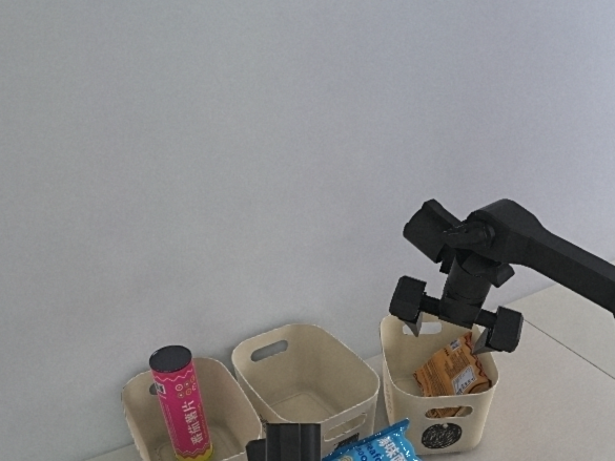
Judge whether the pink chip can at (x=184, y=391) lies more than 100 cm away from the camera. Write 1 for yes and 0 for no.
0

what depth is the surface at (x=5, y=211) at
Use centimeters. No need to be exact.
Approx. 70 cm

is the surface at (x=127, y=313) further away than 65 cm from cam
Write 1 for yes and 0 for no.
1

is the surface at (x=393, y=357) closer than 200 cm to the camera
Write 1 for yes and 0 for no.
1

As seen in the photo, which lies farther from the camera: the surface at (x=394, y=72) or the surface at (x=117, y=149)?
The surface at (x=394, y=72)

